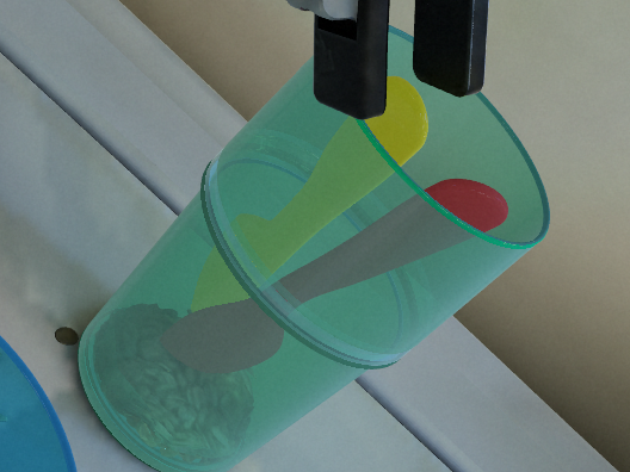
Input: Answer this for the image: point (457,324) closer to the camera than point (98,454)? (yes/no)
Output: no
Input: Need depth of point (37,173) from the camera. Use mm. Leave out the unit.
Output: 570
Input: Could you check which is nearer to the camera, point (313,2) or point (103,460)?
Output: point (313,2)
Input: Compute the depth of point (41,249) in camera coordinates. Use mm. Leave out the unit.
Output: 542
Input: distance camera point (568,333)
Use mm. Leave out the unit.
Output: 761
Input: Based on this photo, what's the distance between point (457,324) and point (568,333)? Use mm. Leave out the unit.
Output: 83
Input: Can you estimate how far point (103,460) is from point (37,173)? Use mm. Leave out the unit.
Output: 122
